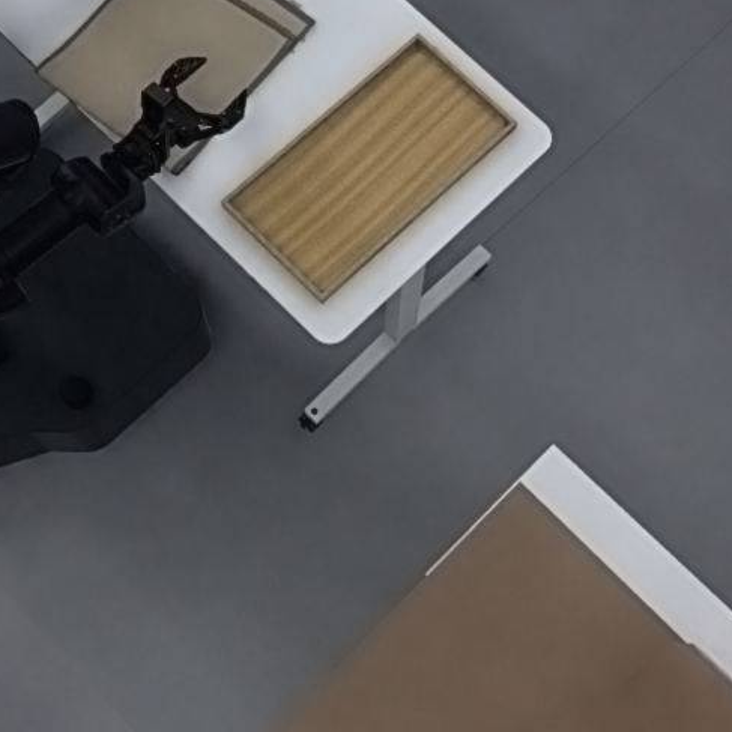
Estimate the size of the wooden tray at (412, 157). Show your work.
Actual size ≈ 48.0 cm
Edges: (275, 249), (461, 81)
Size in the image = √((461 - 275)² + (249 - 81)²) = 251 px
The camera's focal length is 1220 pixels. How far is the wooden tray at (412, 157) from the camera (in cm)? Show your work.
Depth = focal length × actual size / size in the image = 1220 × 48.0 / 251 = 233.3 cm
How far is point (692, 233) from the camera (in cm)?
310.6
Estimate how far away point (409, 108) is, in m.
2.272
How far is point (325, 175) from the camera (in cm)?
222.3
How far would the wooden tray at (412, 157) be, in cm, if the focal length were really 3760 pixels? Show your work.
Depth = focal length × actual size / size in the image = 3760 × 48.0 / 251 = 719.0 cm
